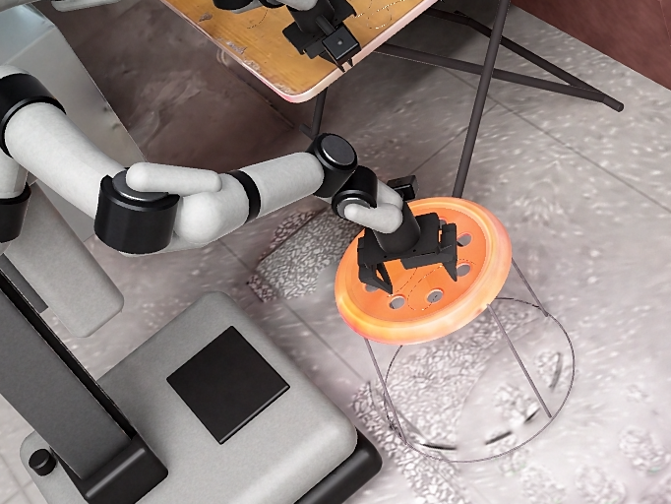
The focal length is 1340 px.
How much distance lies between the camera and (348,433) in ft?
7.045

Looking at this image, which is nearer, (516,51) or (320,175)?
(320,175)

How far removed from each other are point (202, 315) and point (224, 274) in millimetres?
331

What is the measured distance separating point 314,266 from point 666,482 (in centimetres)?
86.2

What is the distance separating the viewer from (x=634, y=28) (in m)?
2.554

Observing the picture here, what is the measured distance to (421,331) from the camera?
2.008m

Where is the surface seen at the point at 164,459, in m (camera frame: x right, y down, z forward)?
(-0.283, 0.343, 2.216)

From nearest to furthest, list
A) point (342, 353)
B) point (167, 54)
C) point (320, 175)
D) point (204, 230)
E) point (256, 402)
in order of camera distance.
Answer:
point (204, 230) < point (320, 175) < point (256, 402) < point (342, 353) < point (167, 54)

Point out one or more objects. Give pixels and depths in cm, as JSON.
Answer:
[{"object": "orange stool", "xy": [397, 330], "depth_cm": 202.1}]

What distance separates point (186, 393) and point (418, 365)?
419 millimetres

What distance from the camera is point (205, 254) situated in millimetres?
2784

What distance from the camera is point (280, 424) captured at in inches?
85.52

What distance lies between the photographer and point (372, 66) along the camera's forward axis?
117.40 inches

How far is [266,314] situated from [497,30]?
710 mm

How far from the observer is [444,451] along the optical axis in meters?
2.257

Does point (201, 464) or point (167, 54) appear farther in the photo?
point (167, 54)

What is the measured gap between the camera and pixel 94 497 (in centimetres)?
211.9

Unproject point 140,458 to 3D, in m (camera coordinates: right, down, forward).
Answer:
(-0.311, 0.329, 2.133)
